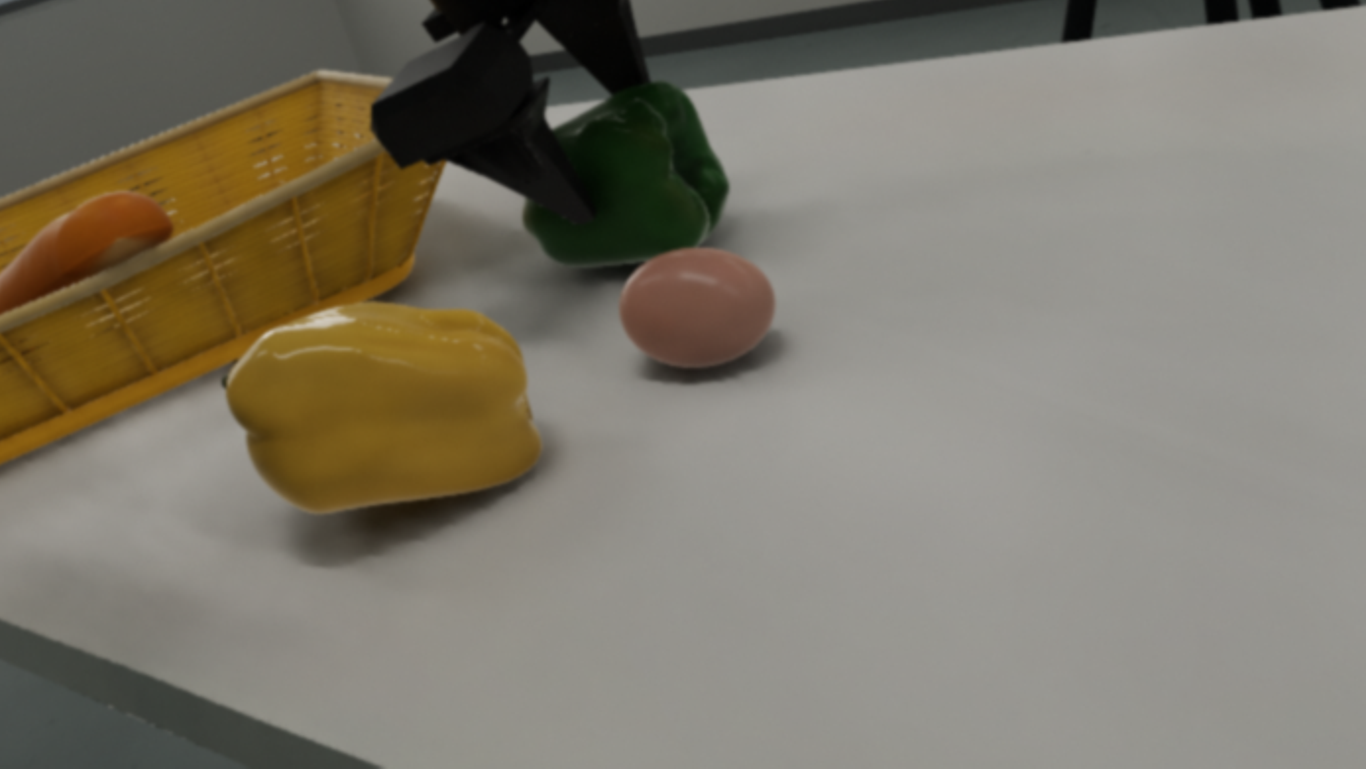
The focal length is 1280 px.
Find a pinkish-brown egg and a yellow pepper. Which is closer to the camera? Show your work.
Pinkish-brown egg: at (673, 305), depth ≈ 45.4 cm
Yellow pepper: at (413, 384), depth ≈ 40.4 cm
Depths: 40.4 < 45.4
Closer to the camera: yellow pepper
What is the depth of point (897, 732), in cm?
27.6
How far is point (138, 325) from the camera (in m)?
0.61
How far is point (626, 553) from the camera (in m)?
0.37
